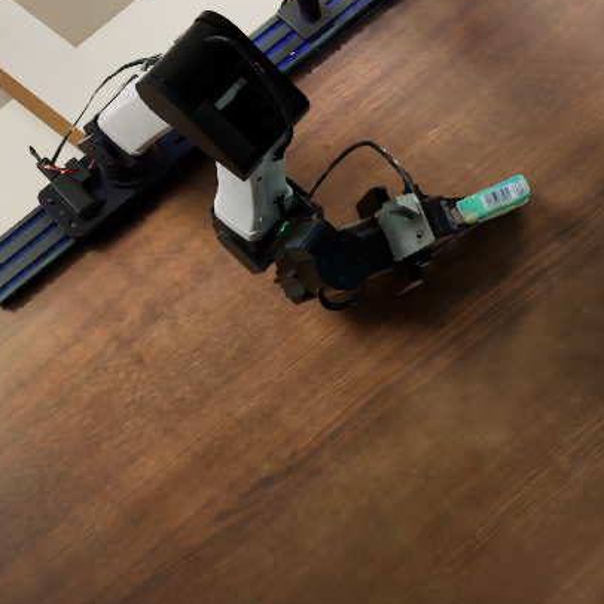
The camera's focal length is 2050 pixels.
Checking the point at (171, 118) against the green tissue pack at (478, 203), the farther from the camera turns out to be the green tissue pack at (478, 203).
The estimated depth of the point at (366, 42) from the camera is 7.2 ft.
The camera sees the point at (109, 384) at a depth of 6.8 ft.
